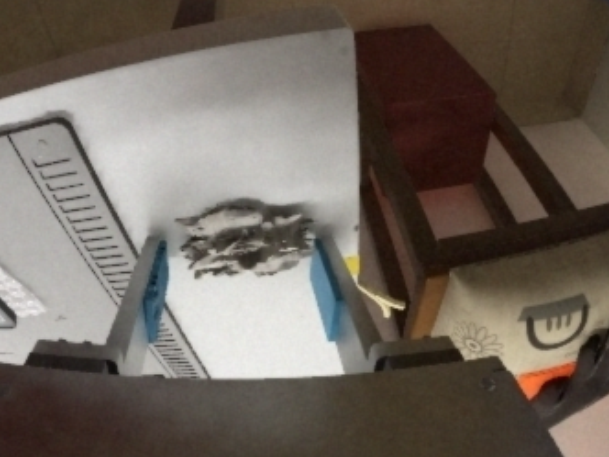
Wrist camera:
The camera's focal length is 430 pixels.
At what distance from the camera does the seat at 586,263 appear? Measured from the camera, the seat at 586,263 is 395 millimetres away.
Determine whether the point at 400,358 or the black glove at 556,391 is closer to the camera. Of the two, the point at 400,358 and the black glove at 556,391, the one nearest the camera is the point at 400,358.
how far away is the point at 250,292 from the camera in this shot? The distance between the lens and the point at 250,292 is 224 millimetres.
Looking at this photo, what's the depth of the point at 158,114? The distance from the camera to the point at 158,114 comes out to 139 millimetres.
